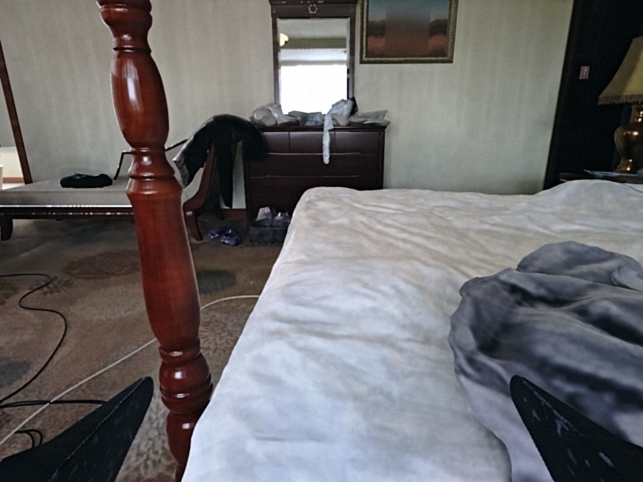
How far from the camera would you say the reddish-brown wooden clothes stand at (165, 305) is? Answer: 64.6 centimeters.
How far from the camera would you say the spot at (476, 203) is? Answer: 153.1 centimeters.
How far from the camera would you say the spot at (600, 297) is? Answer: 44.9 centimeters.
How far from the camera would you say the spot at (99, 330) is? Answer: 174.8 centimeters.
How far from the camera would you say the spot at (495, 324) is? Answer: 49.1 centimeters.
How far from the camera would you say the spot at (316, 314) is? Answer: 64.1 centimeters.
Camera distance of the spot at (603, 215)? Answer: 128.3 centimeters.
